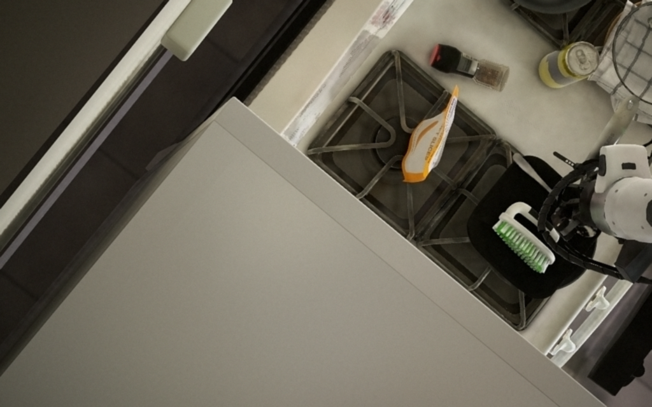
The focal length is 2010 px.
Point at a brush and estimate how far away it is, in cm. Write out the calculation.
Pixel: (516, 233)
Opposite edges: (504, 211), (554, 261)
Apparent span = √((554 - 504)² + (261 - 211)²) = 71 px
True span ≈ 10.4 cm
Depth = focal length · true span / apparent span = 2010 · 10.4 / 71 = 294.4 cm
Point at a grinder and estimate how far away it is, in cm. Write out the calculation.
Pixel: (442, 53)
Opposite edges: (432, 54), (507, 80)
Apparent span = √((507 - 432)² + (80 - 54)²) = 79 px
True span ≈ 12.3 cm
Depth = focal length · true span / apparent span = 2010 · 12.3 / 79 = 312.9 cm
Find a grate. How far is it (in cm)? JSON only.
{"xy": [437, 104], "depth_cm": 309.2}
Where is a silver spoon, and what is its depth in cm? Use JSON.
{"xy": [531, 172], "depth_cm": 301.2}
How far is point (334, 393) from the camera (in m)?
2.446
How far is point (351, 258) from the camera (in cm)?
245.9
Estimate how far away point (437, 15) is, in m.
3.141
